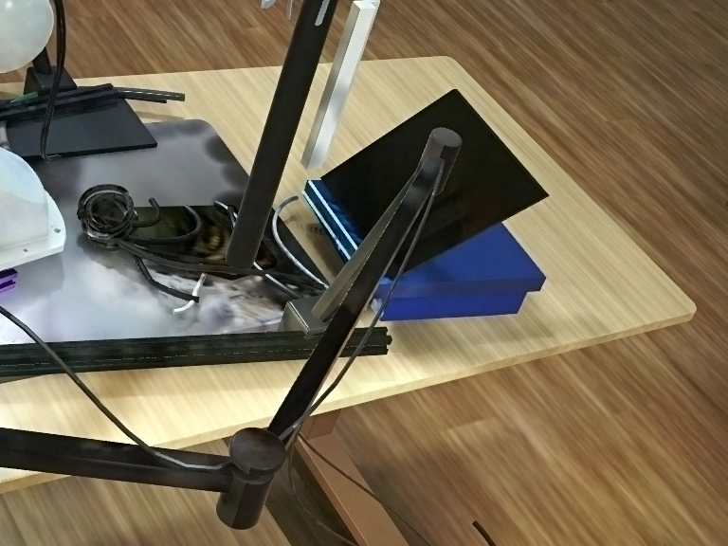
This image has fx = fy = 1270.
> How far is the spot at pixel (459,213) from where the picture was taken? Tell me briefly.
Somewhere near 1.53 m.
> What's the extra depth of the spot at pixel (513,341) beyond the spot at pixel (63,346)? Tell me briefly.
Something like 0.30 m.
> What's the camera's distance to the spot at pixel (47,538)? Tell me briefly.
The spot at pixel (47,538) sits about 2.19 m away.
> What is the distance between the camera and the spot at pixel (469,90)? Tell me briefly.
Around 2.21 m.
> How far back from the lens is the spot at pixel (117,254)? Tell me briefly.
The camera is 1.59 m from the spot at pixel (117,254).
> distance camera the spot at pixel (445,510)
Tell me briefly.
Somewhere near 2.53 m.
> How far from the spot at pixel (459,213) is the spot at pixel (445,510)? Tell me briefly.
Straight line: 1.13 m.
